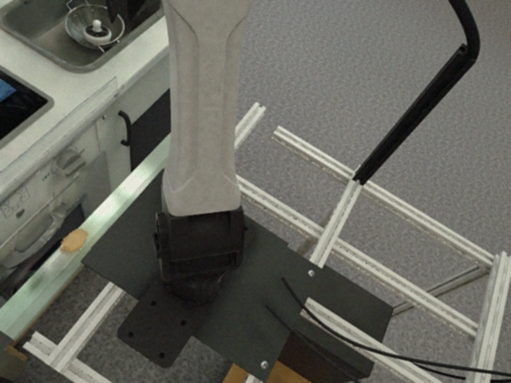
Prompt: Set the gripper width for the oven knob: how wide is it? Reply in plain English.
Response: The real-world width of the oven knob is close to 0.041 meters.

